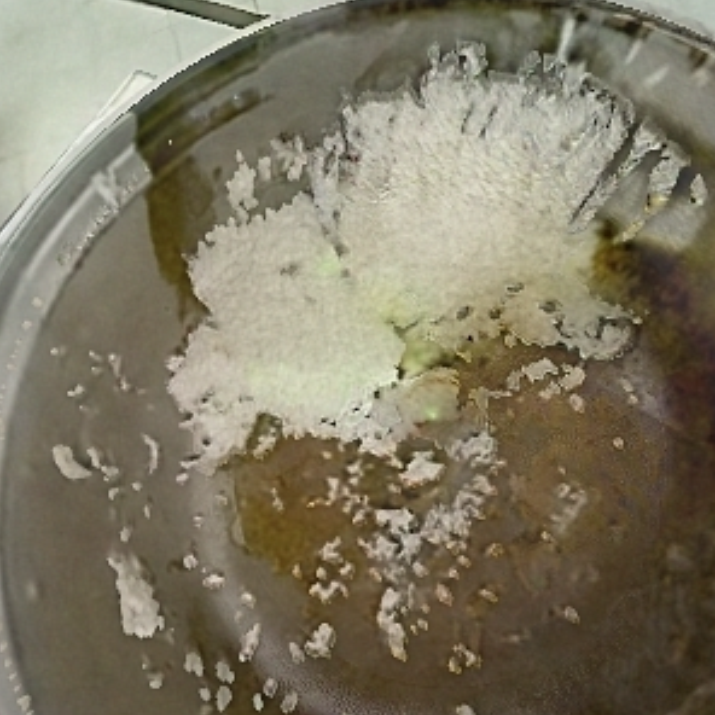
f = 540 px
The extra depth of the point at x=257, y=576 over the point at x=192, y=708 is 0.091 m.
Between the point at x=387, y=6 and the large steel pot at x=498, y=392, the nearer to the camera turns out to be the point at x=387, y=6.
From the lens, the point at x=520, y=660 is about 0.354 m away.
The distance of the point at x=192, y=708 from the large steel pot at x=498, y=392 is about 0.283 m.
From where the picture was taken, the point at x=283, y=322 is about 0.462 m away.
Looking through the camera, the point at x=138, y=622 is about 0.343 m away.
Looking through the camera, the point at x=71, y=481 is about 0.353 m away.
